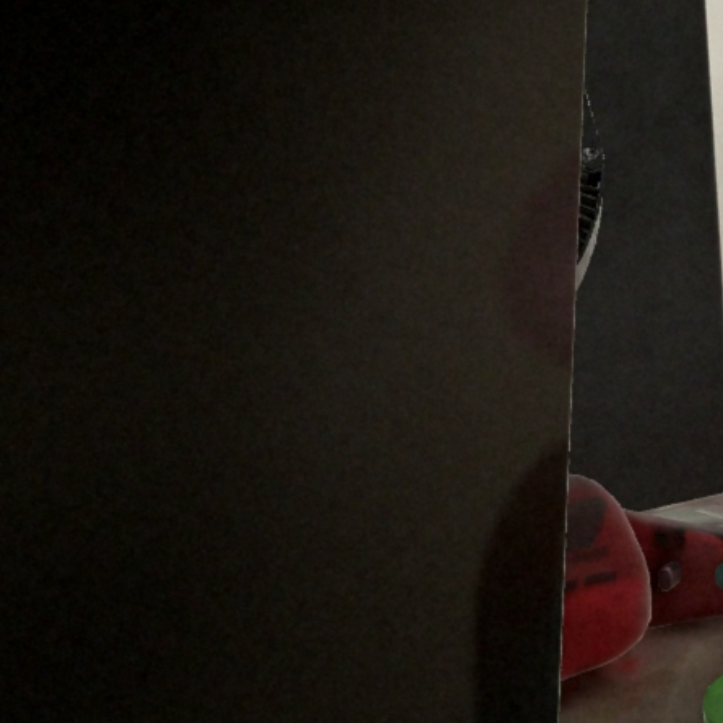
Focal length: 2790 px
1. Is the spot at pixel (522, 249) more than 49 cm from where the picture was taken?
Yes
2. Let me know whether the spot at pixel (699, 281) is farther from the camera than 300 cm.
No
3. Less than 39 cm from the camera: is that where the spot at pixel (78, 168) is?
No
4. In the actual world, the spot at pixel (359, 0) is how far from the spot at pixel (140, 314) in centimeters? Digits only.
10.1
